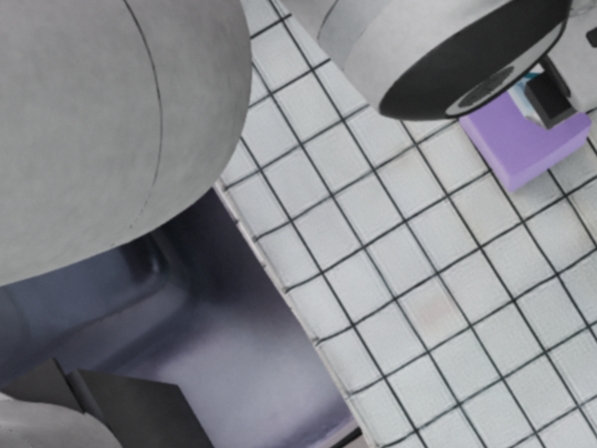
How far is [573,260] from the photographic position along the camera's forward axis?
3.295 feet

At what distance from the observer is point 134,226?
439 millimetres

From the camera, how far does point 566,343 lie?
0.996 meters

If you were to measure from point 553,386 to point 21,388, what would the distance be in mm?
398

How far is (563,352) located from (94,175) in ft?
2.153

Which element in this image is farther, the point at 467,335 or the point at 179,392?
the point at 179,392

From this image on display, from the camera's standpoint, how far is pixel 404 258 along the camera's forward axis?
102.1 cm

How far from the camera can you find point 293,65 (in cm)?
105.5

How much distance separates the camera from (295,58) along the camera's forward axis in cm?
105.6

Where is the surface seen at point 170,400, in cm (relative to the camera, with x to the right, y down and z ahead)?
(-12.2, 16.9, 130.5)

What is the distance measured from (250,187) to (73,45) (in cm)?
65.3

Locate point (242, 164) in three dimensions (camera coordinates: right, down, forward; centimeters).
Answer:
(-4.3, -4.6, 104.9)

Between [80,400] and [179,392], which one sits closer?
[80,400]

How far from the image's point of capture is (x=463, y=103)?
64.7cm

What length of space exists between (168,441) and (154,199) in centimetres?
78.5

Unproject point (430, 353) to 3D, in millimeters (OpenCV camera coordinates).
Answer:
(98, 96, 1008)

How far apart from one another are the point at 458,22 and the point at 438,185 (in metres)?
0.428

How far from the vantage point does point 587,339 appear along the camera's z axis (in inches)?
39.14

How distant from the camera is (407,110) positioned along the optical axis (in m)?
0.635

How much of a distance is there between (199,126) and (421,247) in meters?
0.600
